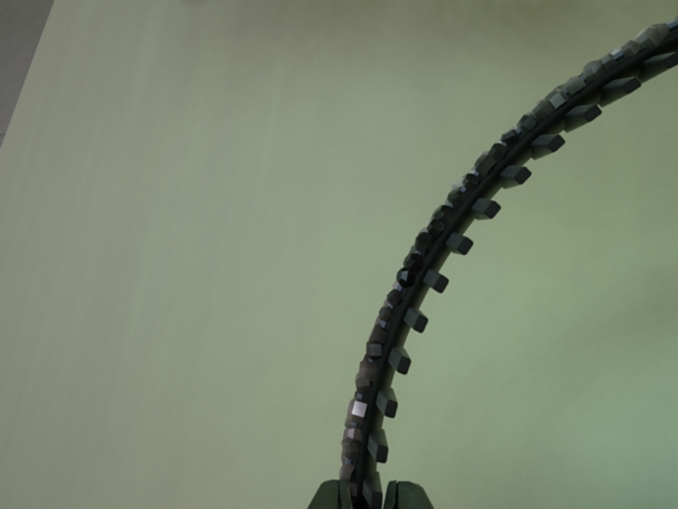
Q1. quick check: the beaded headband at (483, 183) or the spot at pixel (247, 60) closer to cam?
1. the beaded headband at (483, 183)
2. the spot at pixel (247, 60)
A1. 1

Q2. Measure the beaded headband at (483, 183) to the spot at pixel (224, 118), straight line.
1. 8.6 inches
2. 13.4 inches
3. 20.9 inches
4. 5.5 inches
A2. 1

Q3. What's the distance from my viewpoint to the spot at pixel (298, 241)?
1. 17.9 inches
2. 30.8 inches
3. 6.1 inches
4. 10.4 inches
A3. 4

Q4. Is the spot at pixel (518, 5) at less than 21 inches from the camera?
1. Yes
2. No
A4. 1

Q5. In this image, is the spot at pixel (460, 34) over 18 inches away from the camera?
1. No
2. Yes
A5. 1

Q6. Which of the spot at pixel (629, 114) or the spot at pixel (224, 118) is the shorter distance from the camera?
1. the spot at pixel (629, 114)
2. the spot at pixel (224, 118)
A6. 1

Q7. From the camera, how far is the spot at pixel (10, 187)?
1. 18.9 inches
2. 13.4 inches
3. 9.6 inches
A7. 2

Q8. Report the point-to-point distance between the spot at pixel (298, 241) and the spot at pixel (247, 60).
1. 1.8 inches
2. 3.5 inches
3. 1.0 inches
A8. 2

